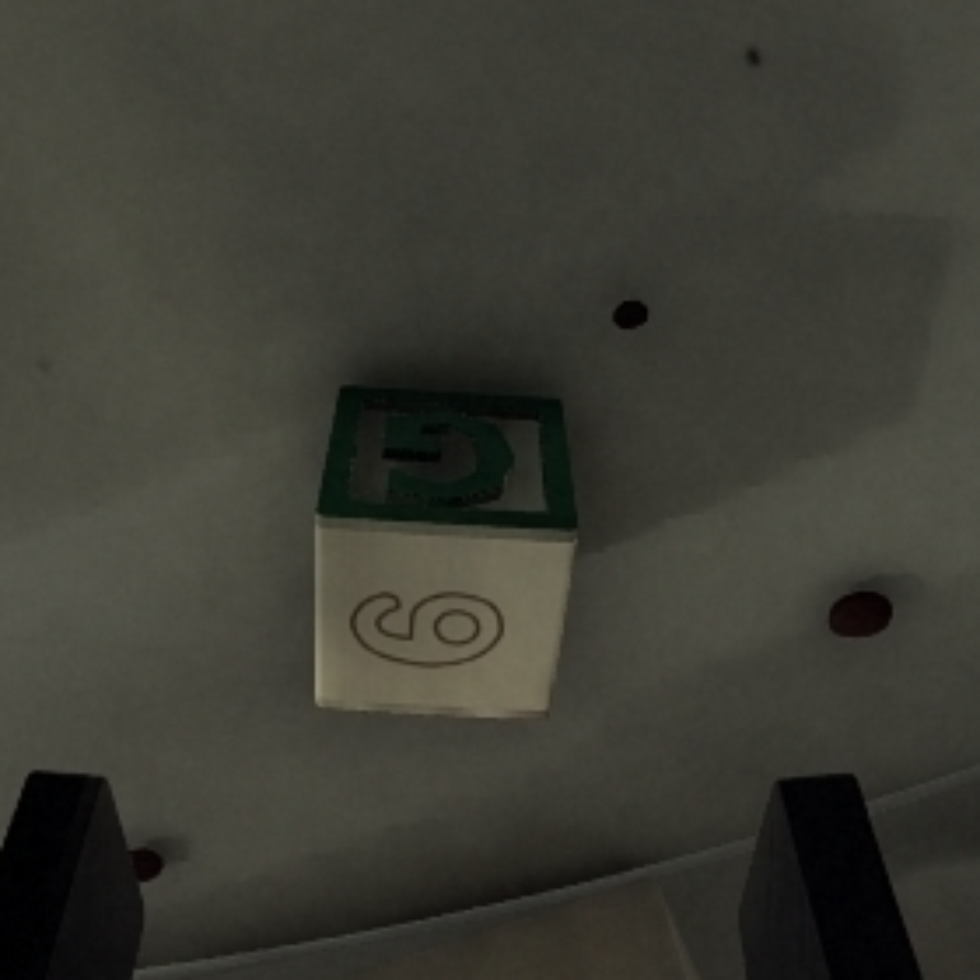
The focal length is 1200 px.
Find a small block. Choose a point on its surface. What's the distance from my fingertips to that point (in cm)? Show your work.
Where the fingertips would meet: pixel (443, 817), depth ≈ 10.1 cm
Small block: pixel (421, 533), depth ≈ 13.1 cm
Ahead = object depth - fingertip depth = 13.1 - 10.1 = 3.0 cm
Right of the fingertips ≈ -0.3 cm
Down from the fingertips ≈ -2.1 cm
Straight-line distance = √(ahead² + right² + down²) = √(3.0² + (-0.3)² + (-2.1)²) = 3.7 cm
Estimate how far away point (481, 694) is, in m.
0.142
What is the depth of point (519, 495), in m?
0.139
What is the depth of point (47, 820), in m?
0.087
